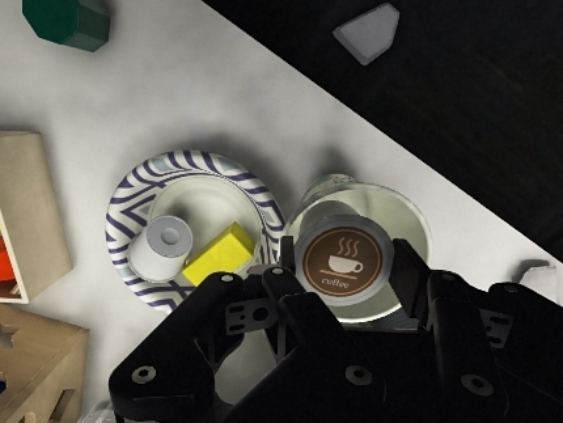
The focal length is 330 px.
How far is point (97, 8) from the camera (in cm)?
23.4
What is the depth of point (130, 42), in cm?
25.3
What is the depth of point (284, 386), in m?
0.078
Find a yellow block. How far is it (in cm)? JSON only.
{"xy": [217, 250], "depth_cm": 27.8}
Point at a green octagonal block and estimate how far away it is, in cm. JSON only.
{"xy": [83, 26], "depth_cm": 22.1}
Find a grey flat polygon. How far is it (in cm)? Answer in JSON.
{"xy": [384, 22], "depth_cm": 81.6}
